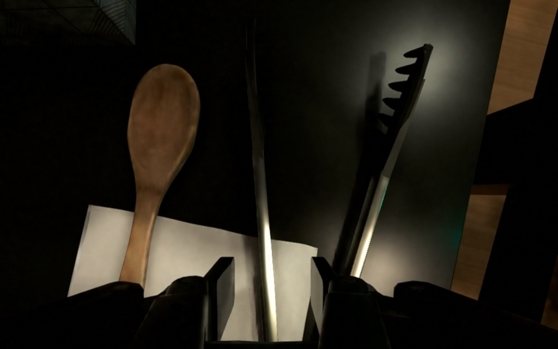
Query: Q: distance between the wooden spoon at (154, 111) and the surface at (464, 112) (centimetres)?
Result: About 22.7 cm
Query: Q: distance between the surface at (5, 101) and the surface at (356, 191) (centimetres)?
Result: About 26.7 cm
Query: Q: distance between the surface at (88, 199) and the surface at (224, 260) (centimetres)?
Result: About 14.0 cm
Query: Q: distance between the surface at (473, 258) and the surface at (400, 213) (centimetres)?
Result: About 94.2 cm
